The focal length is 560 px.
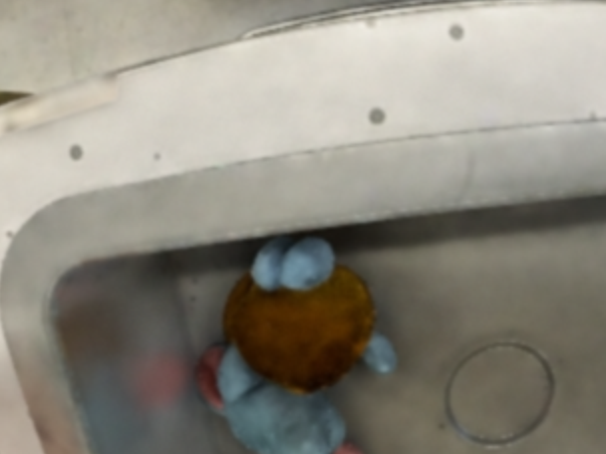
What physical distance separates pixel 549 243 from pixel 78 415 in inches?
5.84

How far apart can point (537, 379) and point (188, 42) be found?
59.7 centimetres

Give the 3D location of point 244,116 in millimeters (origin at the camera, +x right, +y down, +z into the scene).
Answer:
(-11, -22, 108)

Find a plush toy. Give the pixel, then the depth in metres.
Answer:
[280,357], 0.150 metres

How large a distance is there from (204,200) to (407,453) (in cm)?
13.1

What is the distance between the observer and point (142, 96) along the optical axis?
10.9cm

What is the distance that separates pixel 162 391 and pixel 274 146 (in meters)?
0.094

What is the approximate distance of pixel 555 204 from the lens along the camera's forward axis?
0.170 m

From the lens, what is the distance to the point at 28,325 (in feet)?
0.384

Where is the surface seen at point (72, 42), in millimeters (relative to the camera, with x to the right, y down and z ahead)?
(-295, -248, 671)

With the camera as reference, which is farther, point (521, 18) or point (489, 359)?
point (489, 359)

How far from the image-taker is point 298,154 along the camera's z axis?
4.18 inches

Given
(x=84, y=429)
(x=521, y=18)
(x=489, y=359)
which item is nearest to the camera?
(x=521, y=18)

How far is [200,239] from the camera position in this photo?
110 millimetres

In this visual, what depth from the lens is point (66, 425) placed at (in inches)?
4.76

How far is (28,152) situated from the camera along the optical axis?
112 millimetres

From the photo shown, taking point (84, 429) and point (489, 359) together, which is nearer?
point (84, 429)

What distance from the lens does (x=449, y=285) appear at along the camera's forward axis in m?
0.178
